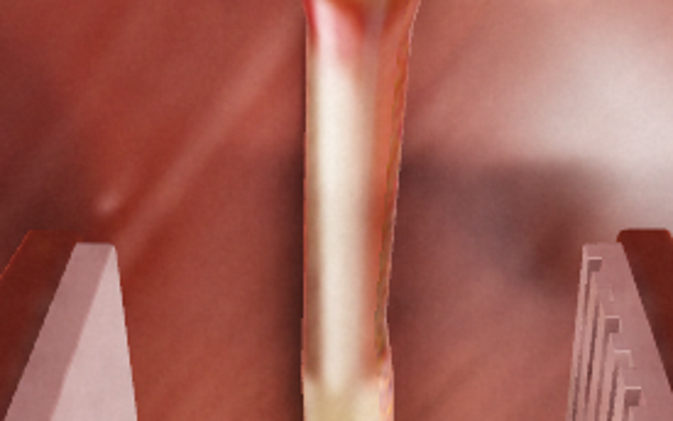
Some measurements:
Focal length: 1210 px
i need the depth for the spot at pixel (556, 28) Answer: About 0.100 meters.
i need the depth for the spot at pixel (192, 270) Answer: About 0.113 meters.
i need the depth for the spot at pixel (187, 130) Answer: About 0.105 meters.
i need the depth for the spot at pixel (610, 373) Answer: About 0.086 meters.
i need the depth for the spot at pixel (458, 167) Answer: About 0.107 meters.
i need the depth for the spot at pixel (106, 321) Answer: About 0.095 meters.
